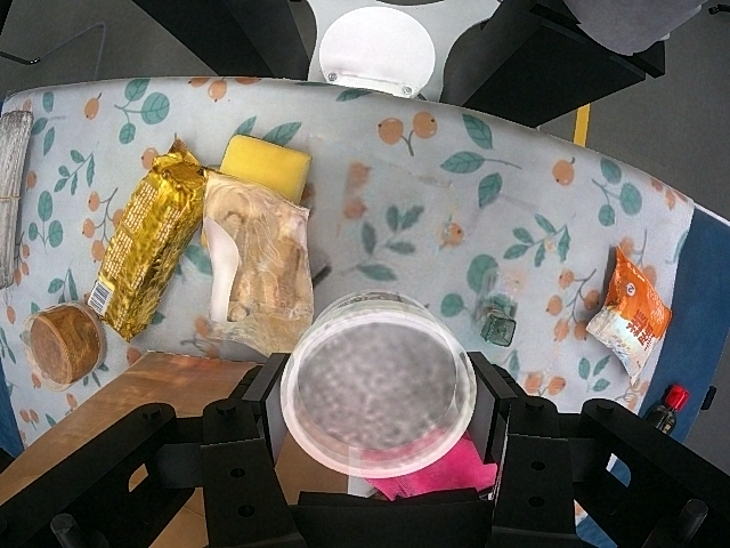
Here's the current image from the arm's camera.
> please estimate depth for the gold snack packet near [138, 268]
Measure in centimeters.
25.3 centimetres
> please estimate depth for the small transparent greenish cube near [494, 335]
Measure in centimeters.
29.4 centimetres
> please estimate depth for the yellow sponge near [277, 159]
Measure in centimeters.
26.1 centimetres
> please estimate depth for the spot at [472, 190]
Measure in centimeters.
29.0 centimetres
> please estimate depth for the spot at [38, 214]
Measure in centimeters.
29.1 centimetres
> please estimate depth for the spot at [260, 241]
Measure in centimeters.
24.2 centimetres
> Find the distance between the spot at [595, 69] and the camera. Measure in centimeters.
30.0 centimetres
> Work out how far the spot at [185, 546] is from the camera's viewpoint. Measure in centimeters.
11.0 centimetres
